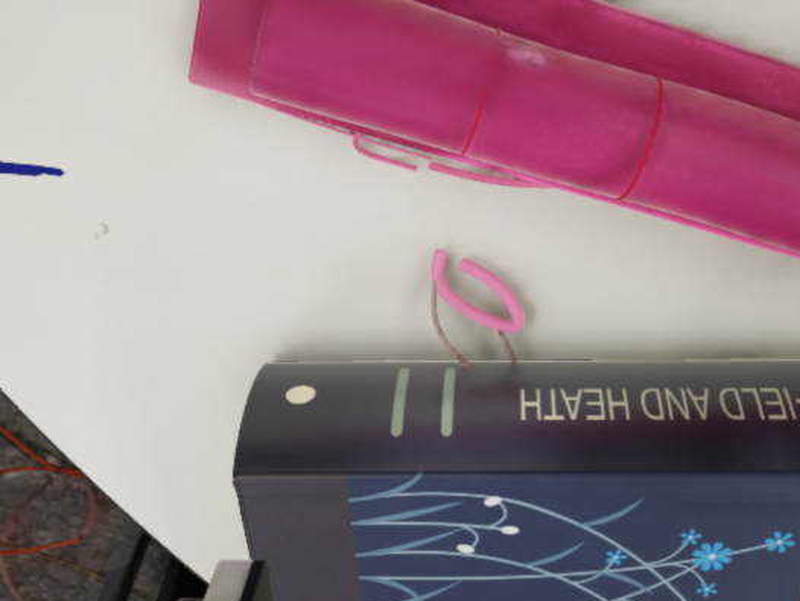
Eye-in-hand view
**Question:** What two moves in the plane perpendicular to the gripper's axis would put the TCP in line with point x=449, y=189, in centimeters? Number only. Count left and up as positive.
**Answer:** 2.1, 2.7

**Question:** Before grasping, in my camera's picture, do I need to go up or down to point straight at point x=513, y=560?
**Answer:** down

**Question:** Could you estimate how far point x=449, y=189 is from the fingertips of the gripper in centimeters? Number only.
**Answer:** 11.7

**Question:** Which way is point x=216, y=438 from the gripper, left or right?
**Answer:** left

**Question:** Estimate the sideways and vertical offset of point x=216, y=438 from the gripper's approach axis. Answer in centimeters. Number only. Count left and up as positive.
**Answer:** 9.0, -5.0

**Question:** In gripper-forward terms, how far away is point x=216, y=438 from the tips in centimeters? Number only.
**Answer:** 12.6

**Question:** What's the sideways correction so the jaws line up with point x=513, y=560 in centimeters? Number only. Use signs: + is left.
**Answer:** 0.5

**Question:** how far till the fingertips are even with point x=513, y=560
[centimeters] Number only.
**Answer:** 7.8

